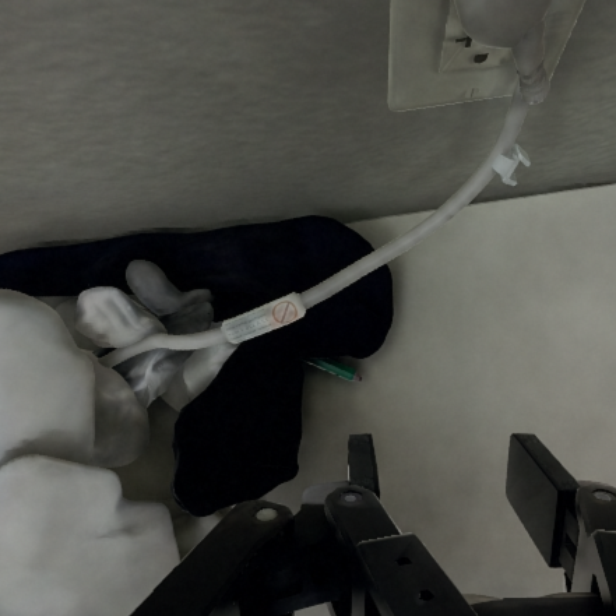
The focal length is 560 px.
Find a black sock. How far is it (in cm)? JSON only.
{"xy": [215, 474], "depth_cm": 25.3}
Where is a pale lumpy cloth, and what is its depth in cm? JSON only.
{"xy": [108, 320], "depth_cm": 26.7}
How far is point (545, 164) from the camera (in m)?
0.322
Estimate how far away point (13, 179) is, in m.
0.267
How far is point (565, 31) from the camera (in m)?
0.213
